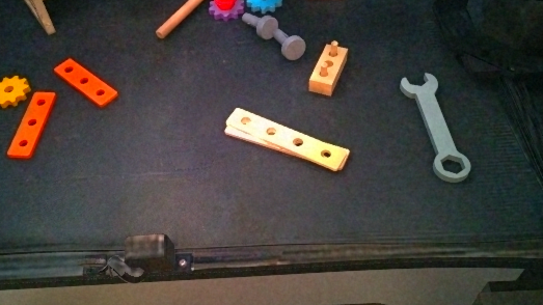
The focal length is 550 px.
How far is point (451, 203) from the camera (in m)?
0.596
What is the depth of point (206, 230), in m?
0.606
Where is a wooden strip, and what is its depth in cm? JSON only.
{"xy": [259, 126], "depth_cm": 67.6}
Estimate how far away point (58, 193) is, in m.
0.658
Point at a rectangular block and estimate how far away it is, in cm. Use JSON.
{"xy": [326, 71], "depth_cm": 69.5}
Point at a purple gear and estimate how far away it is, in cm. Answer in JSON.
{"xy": [231, 12], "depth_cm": 81.7}
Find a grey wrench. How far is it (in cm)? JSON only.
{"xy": [442, 150], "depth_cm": 62.8}
